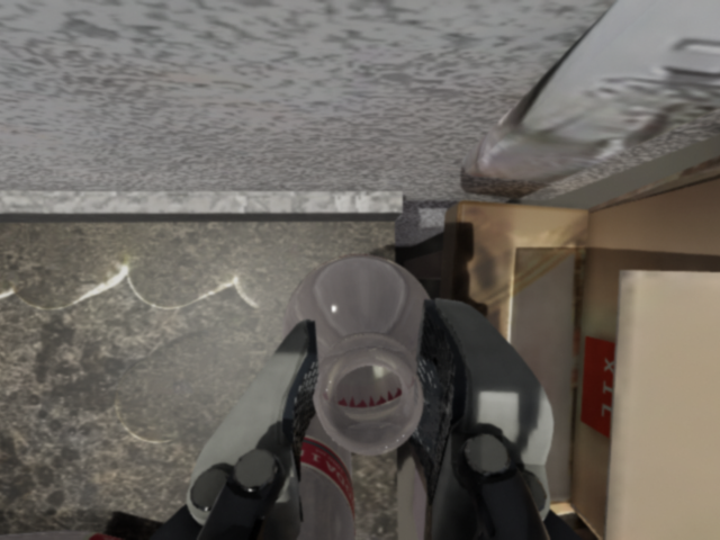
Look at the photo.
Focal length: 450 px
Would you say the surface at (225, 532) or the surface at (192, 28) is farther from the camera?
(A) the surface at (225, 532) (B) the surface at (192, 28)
(B) the surface at (192, 28)
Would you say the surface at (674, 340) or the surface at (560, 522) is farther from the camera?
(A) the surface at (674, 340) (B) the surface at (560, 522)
(A) the surface at (674, 340)
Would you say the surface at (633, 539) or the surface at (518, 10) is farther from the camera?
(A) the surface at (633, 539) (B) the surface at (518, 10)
(A) the surface at (633, 539)
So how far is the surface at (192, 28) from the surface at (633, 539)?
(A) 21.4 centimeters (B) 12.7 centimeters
(A) 21.4 centimeters
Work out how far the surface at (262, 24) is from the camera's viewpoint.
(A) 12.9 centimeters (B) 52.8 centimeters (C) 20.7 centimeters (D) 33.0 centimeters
(A) 12.9 centimeters
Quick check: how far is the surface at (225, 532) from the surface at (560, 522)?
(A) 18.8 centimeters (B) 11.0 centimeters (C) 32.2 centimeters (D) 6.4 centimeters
(D) 6.4 centimeters
